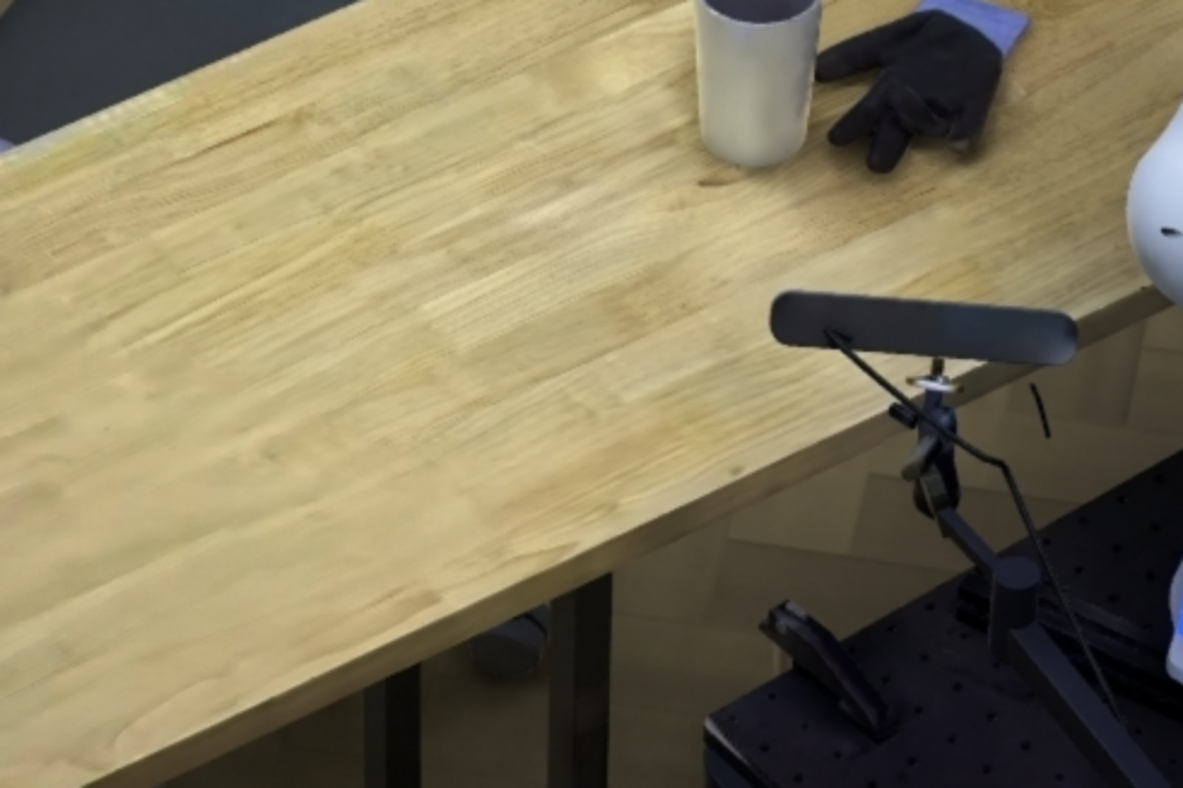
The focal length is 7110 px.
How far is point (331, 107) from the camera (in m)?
4.642
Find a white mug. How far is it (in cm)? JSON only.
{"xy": [769, 68], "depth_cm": 453.6}
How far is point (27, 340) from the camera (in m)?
4.472
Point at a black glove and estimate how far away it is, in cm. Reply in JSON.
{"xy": [923, 80], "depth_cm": 464.5}
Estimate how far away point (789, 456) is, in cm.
440.1
